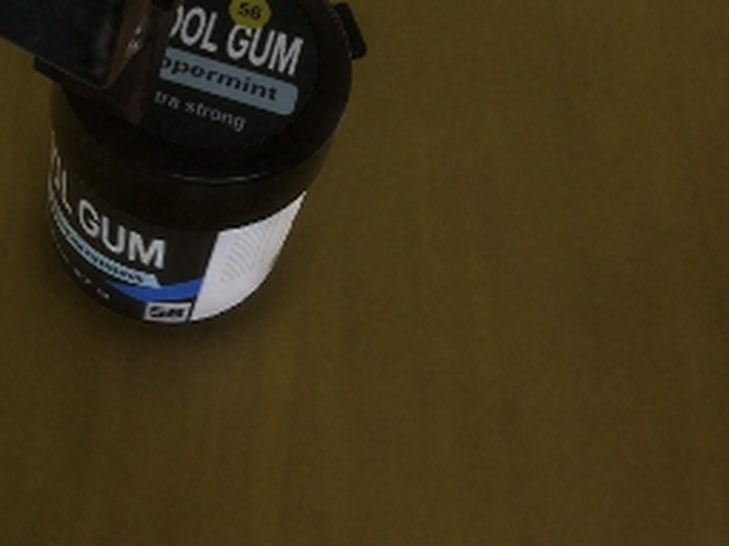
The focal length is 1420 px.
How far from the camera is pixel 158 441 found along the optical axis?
1.128 feet

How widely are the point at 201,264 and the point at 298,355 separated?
0.050 metres

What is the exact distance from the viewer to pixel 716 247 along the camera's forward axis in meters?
0.405

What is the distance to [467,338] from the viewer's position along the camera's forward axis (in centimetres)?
37.5

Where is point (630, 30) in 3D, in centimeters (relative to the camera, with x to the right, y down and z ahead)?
(7.9, -7.3, 43.1)

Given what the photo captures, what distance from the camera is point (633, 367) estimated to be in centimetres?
38.3

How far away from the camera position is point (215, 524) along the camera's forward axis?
1.112 feet

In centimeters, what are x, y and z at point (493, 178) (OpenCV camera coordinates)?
(3.5, -2.6, 39.8)

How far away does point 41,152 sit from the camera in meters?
0.369

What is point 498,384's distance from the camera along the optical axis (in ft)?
1.219

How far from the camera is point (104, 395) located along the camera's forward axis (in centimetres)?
34.5

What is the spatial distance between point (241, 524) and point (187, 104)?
0.352 ft

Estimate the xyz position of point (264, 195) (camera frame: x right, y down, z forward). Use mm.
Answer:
(-21, -16, 296)

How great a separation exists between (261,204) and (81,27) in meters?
0.124

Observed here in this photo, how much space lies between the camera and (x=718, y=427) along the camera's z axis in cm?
38.1

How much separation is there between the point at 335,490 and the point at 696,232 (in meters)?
0.130
